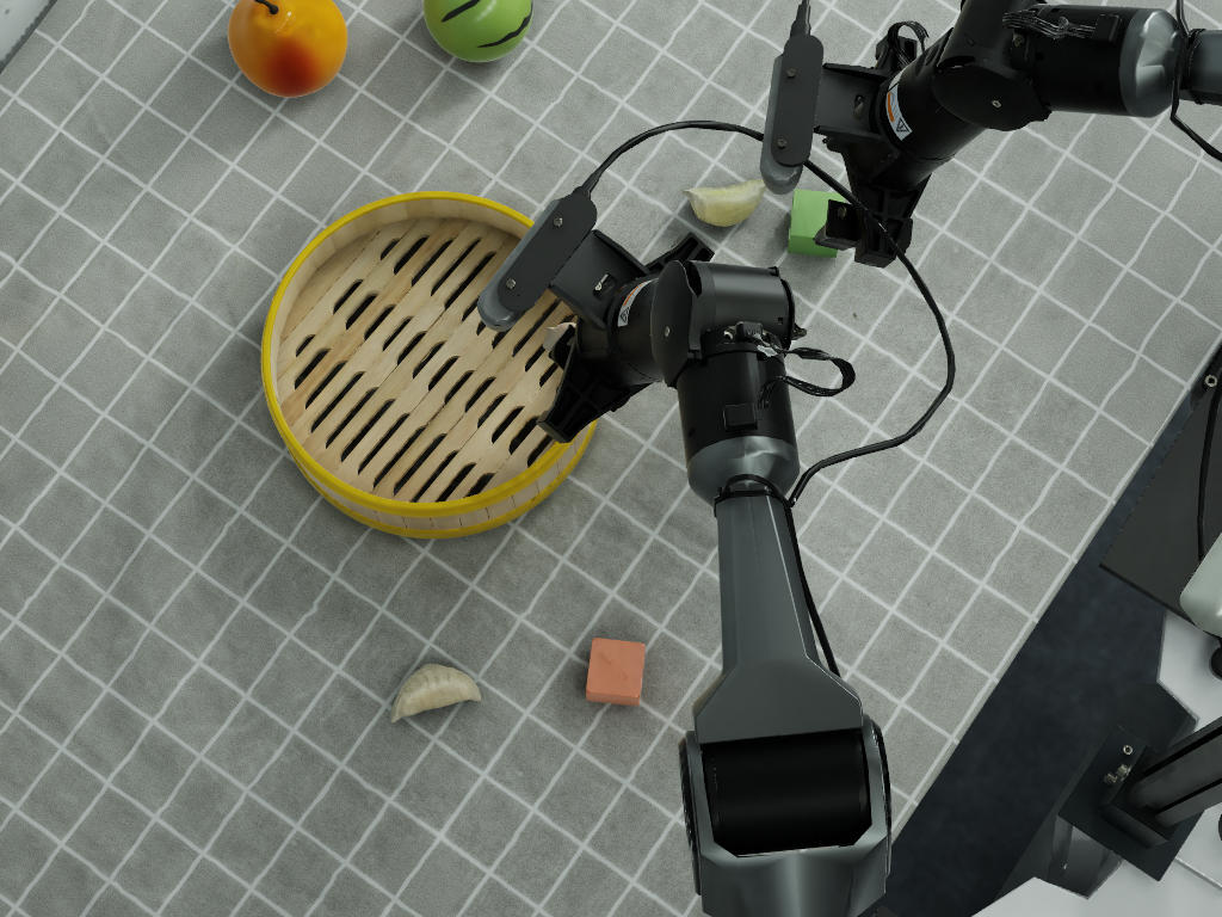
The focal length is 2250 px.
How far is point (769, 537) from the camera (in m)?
1.101
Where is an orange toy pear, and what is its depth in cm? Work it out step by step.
Position in the image: (301, 66)
Edge pixels: (230, 48), (347, 48)
Apparent span = 347 - 230 = 117 px
Real span ~ 7.8 cm
Distance from the camera = focal length * real span / apparent span = 2250 * 7.8 / 117 = 150.0 cm
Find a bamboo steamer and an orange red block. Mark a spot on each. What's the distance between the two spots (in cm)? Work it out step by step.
Bamboo steamer: at (309, 306), depth ~ 148.5 cm
Orange red block: at (624, 662), depth ~ 141.2 cm
Offset across the image ~ 30.9 cm
Depth offset = 148.5 - 141.2 = 7.3 cm
Total distance = sqrt(offset across the image**2 + depth offset**2) = sqrt(30.9**2 + 7.3**2) = 31.8 cm
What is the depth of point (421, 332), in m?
1.482
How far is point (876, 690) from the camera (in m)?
1.439
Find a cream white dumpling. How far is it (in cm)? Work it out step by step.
Position in the image: (417, 696)
Edge pixels: (396, 696), (471, 677)
Apparent span = sqrt((471 - 396)**2 + (696 - 677)**2) = 77 px
Real span ~ 4.9 cm
Distance from the camera = focal length * real span / apparent span = 2250 * 4.9 / 77 = 143.2 cm
